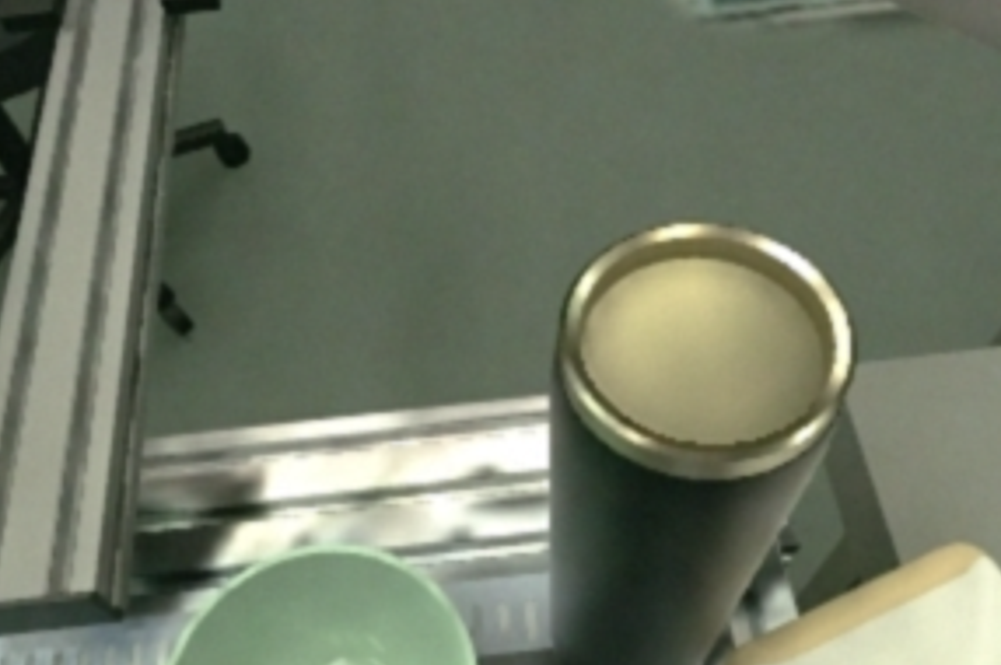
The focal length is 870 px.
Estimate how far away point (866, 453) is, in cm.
37.8
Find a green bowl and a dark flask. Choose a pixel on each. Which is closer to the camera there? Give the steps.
Green bowl: pixel (348, 656), depth ≈ 34.9 cm
Dark flask: pixel (673, 432), depth ≈ 17.4 cm
Depths: 17.4 < 34.9
Closer to the camera: dark flask
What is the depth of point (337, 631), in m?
0.349
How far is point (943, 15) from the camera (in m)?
0.082
